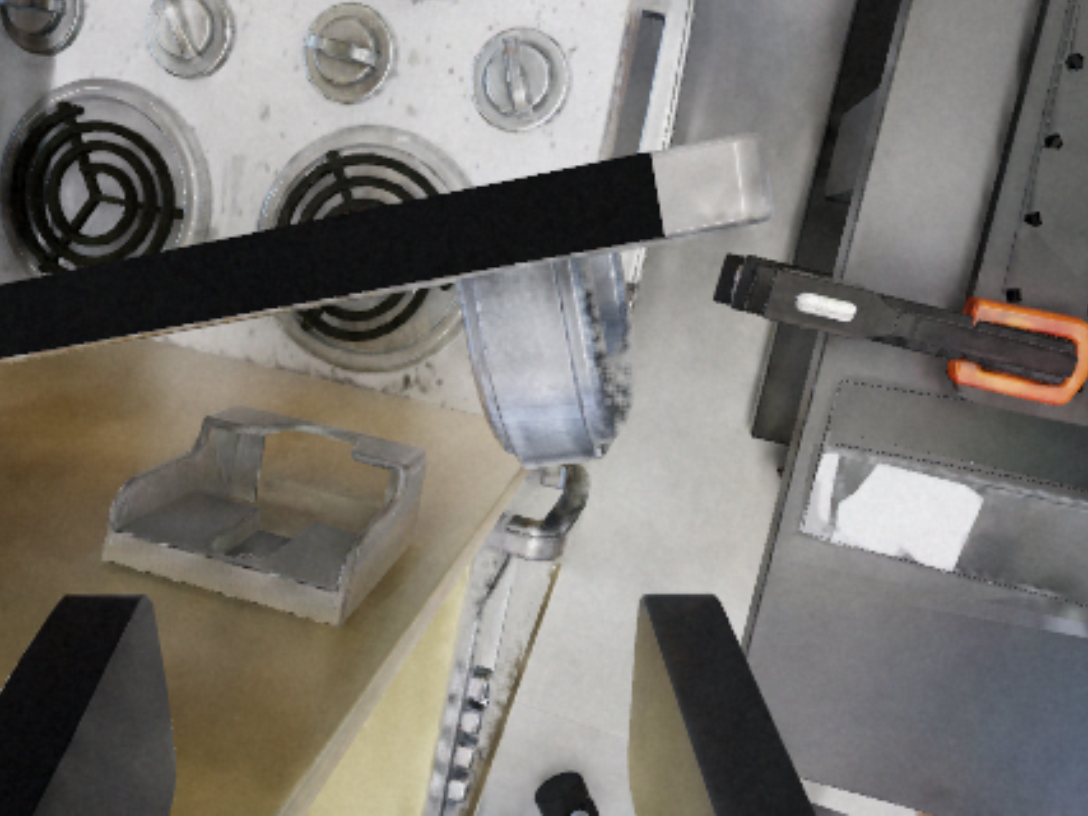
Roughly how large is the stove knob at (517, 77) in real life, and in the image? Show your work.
Actual size ≈ 3.5 cm
Edges: (498, 107), (537, 48)
Apparent size = √((537 − 498)² + (107 − 48)²) = 71 px
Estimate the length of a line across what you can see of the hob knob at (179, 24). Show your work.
Actual size ≈ 3.6 cm
Edges: (155, 14), (213, 39)
Apparent size = √((213 − 155)² + (39 − 14)²) = 63 px
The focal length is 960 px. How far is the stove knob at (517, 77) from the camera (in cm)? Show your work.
Depth = focal length × actual size / apparent size = 960 × 3.5 / 71 = 47.3 cm
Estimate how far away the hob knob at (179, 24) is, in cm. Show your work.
Depth = focal length × actual size / apparent size = 960 × 3.6 / 63 = 54.9 cm
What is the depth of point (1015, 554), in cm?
33.4
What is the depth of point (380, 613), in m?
0.259
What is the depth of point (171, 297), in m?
0.109
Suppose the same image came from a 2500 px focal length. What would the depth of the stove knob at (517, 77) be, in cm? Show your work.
Depth = focal length × actual size / apparent size = 2500 × 3.5 / 71 = 123.2 cm
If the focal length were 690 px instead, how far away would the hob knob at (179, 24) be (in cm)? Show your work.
Depth = focal length × actual size / apparent size = 690 × 3.6 / 63 = 39.4 cm
